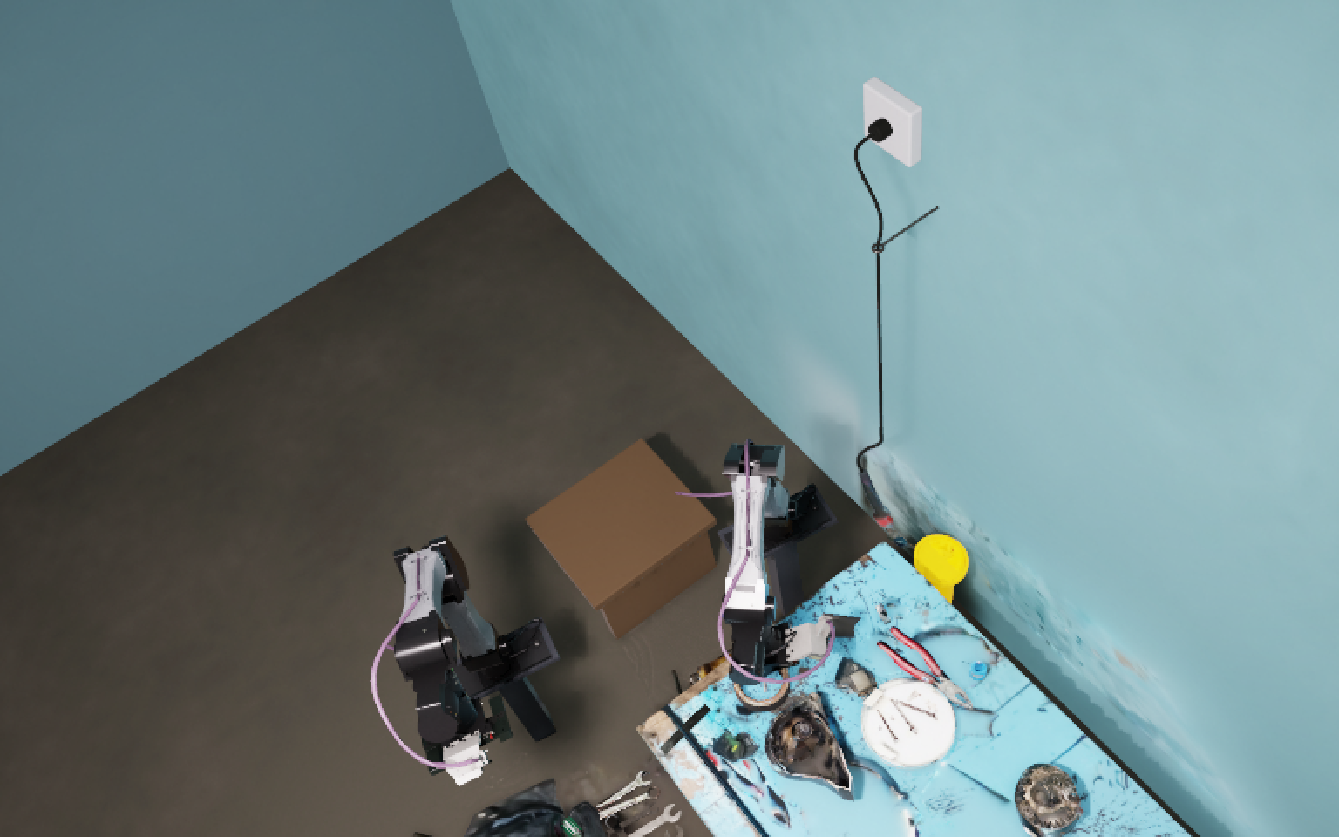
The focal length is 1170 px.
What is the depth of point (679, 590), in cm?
272.7
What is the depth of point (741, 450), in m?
2.010
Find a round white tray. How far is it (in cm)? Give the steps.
Location: (881, 743)
Edge pixels: (861, 723), (954, 723)
Size in pixels = 954 - 861 = 93 px
Actual size: about 16.6 cm
Distance = focal length * actual size / size in pixels = 1170 * 16.6 / 93 = 208.8 cm
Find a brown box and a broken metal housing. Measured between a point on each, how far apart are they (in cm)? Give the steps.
Brown box: pixel (633, 569), depth: about 253.4 cm
Broken metal housing: pixel (801, 734), depth: about 201.0 cm
Offset in the image plane: about 37.3 cm
Depth offset = 253.4 - 201.0 = 52.4 cm
Distance = sqrt(offset in the image plane^2 + depth offset^2) = sqrt(37.3^2 + 52.4^2) = 64.3 cm
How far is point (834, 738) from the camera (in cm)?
206.2
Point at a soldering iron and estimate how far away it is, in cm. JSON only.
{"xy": [869, 489], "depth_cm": 229.1}
